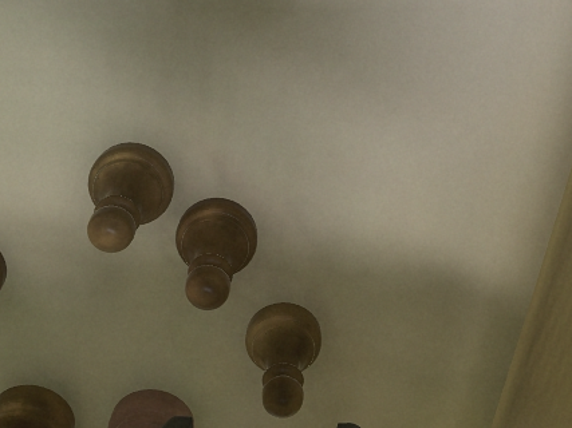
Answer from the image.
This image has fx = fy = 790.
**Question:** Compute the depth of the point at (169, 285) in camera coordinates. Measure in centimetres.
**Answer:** About 14 centimetres.

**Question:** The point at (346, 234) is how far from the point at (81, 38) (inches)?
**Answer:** Somewhere around 2 inches.

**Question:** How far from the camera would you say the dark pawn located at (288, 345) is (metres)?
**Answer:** Around 0.13 metres.

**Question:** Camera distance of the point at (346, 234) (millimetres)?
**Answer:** 130 millimetres or so.

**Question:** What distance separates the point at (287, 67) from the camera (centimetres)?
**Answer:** It's roughly 12 centimetres from the lens.

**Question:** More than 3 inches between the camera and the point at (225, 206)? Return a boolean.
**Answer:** true

